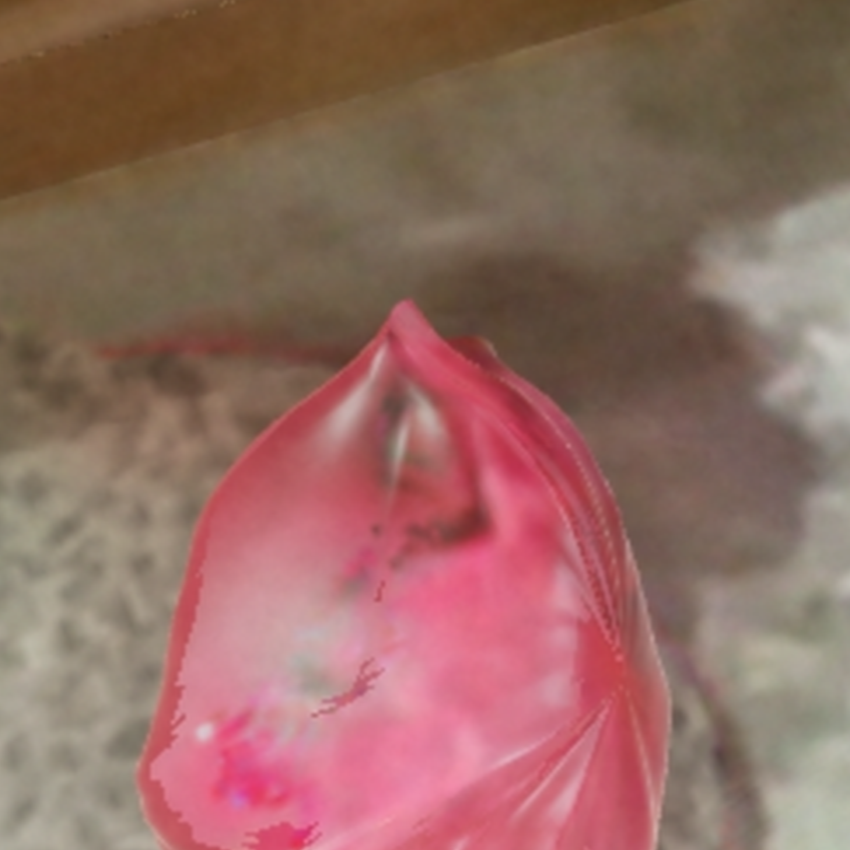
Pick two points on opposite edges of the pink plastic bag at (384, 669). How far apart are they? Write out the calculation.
Physical size ≈ 14.3 cm
Opposite edges: (192, 541), (653, 848)
Apparent size = √((653 - 192)² + (848 - 541)²) = 554 px
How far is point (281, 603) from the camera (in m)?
0.522
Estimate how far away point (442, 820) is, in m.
0.487
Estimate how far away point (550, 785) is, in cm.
51.1
